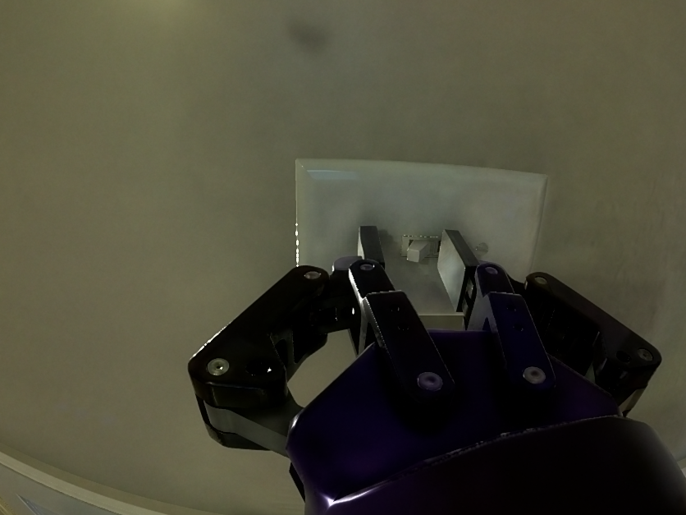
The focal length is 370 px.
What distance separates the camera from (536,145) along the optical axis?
0.160 meters

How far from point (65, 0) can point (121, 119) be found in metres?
0.088

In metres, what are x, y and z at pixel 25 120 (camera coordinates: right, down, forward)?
(-0.191, -0.083, 0.151)

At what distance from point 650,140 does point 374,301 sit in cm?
19.8

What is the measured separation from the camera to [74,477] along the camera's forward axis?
0.291m

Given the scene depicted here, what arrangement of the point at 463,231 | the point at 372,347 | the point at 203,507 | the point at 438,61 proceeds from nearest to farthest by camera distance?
the point at 372,347 → the point at 438,61 → the point at 463,231 → the point at 203,507

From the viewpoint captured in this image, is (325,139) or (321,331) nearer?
(321,331)

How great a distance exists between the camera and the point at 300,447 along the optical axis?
0.215 feet

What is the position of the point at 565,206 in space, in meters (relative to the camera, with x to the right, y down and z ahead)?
(0.120, -0.028, 0.172)

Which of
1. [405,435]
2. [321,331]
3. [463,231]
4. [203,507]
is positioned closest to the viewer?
[405,435]

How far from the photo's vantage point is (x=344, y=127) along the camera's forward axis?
16.0cm

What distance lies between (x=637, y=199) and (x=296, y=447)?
22.5 centimetres

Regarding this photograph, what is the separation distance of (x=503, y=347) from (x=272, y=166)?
0.423ft

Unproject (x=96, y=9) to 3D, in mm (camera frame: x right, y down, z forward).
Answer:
(-130, -131, 131)

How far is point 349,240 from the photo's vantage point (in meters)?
0.176

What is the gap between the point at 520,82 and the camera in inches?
5.84

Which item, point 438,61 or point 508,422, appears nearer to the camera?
point 508,422

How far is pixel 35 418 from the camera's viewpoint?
256mm

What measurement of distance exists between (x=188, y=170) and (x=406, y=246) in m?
0.114

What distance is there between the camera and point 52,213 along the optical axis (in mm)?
175

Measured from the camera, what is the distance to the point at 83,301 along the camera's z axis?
0.649ft

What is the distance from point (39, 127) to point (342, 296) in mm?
202

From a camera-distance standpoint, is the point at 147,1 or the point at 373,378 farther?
the point at 147,1
